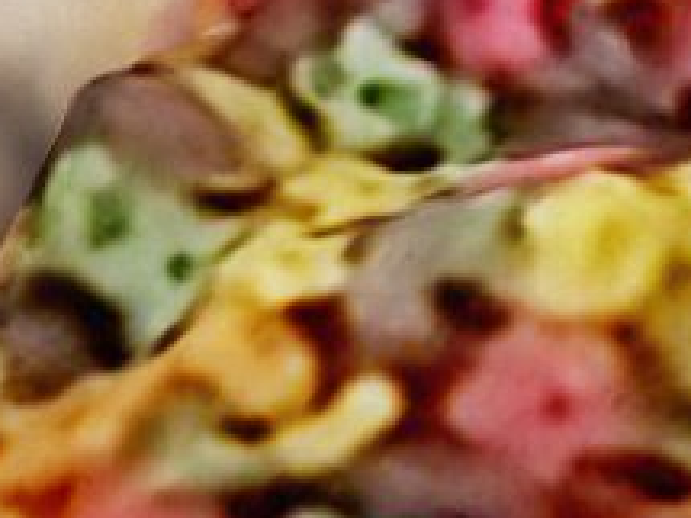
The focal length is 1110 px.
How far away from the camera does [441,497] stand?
0.119m

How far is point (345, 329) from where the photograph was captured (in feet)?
0.418

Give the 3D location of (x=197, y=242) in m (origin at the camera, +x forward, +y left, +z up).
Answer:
(0.143, 0.019, 0.002)

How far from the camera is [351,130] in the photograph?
0.162 metres

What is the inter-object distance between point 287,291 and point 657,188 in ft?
0.153

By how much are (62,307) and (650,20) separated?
90 mm

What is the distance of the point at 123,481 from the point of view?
11.7 centimetres

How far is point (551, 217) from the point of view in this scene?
0.130 metres

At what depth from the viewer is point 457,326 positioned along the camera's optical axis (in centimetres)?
12.9

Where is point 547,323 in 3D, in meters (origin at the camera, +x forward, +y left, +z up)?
(0.128, -0.023, -0.007)

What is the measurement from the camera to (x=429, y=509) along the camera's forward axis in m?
0.118

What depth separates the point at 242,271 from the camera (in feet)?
0.443

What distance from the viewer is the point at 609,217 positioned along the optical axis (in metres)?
0.130

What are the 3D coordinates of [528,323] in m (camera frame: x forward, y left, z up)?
(0.128, -0.021, -0.008)
